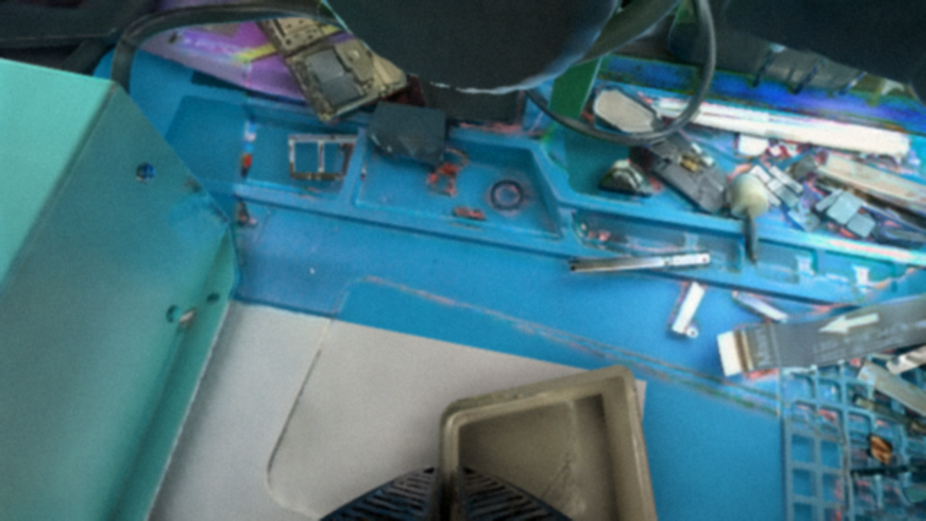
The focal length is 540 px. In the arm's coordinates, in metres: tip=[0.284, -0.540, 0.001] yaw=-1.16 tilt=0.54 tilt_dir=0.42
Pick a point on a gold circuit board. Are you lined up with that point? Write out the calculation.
Gold circuit board: at (342, 70)
Where the gripper would land: (451, 479)
Gap right in the picture ~ -0.044 m
Gap up in the picture ~ 0.145 m
Picture right, in the arm's axes = (cos(yaw), sin(yaw)) = (cos(-1.16), sin(-1.16)) = (0.399, -0.917)
Picture up, in the arm's axes = (-sin(yaw), cos(yaw)) = (0.917, 0.399)
Move = gap right * picture right + gap up * picture up = -0.044 * (0.399, -0.917) + 0.145 * (0.917, 0.399) = (0.115, 0.098) m
Goal = tip + move = (0.284, -0.540) + (0.115, 0.098) = (0.399, -0.442) m
Distance to move = sqrt(0.115**2 + 0.098**2) = 0.151 m
Lined up (within 0.02 m)? 0.151 >= 0.02, so no
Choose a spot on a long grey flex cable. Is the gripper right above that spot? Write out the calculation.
Long grey flex cable: at (860, 335)
Where the gripper would land: (451, 479)
Gap right in the picture ~ 0.132 m
Gap up in the picture ~ 0.044 m
Picture right, in the arm's axes = (cos(yaw), sin(yaw)) = (cos(-1.16), sin(-1.16)) = (0.399, -0.917)
Picture up, in the arm's axes = (-sin(yaw), cos(yaw)) = (0.917, 0.399)
Move = gap right * picture right + gap up * picture up = 0.132 * (0.399, -0.917) + 0.044 * (0.917, 0.399) = (0.093, -0.103) m
Goal = tip + move = (0.284, -0.540) + (0.093, -0.103) = (0.377, -0.643) m
Distance to move = sqrt(0.093**2 + (-0.103)**2) = 0.139 m
Lined up (within 0.02 m)? 0.139 >= 0.02, so no
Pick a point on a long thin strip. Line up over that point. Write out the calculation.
Long thin strip: at (722, 117)
Where the gripper would land: (451, 479)
Gap right in the picture ~ 0.102 m
Gap up in the picture ~ 0.129 m
Picture right, in the arm's axes = (cos(yaw), sin(yaw)) = (cos(-1.16), sin(-1.16)) = (0.399, -0.917)
Picture up, in the arm's axes = (-sin(yaw), cos(yaw)) = (0.917, 0.399)
Move = gap right * picture right + gap up * picture up = 0.102 * (0.399, -0.917) + 0.129 * (0.917, 0.399) = (0.159, -0.042) m
Goal = tip + move = (0.284, -0.540) + (0.159, -0.042) = (0.443, -0.582) m
Distance to move = sqrt(0.159**2 + (-0.042)**2) = 0.164 m
Lined up before the move (within 0.02 m)? 0.164 >= 0.02, so no
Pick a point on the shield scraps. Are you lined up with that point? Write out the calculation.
Shield scraps: at (838, 210)
Where the gripper would land: (451, 479)
Gap right in the picture ~ 0.136 m
Gap up in the picture ~ 0.088 m
Picture right, in the arm's axes = (cos(yaw), sin(yaw)) = (cos(-1.16), sin(-1.16)) = (0.399, -0.917)
Picture up, in the arm's axes = (-sin(yaw), cos(yaw)) = (0.917, 0.399)
Move = gap right * picture right + gap up * picture up = 0.136 * (0.399, -0.917) + 0.088 * (0.917, 0.399) = (0.135, -0.090) m
Goal = tip + move = (0.284, -0.540) + (0.135, -0.090) = (0.419, -0.630) m
Distance to move = sqrt(0.135**2 + (-0.090)**2) = 0.162 m
Lined up (within 0.02 m)? 0.162 >= 0.02, so no
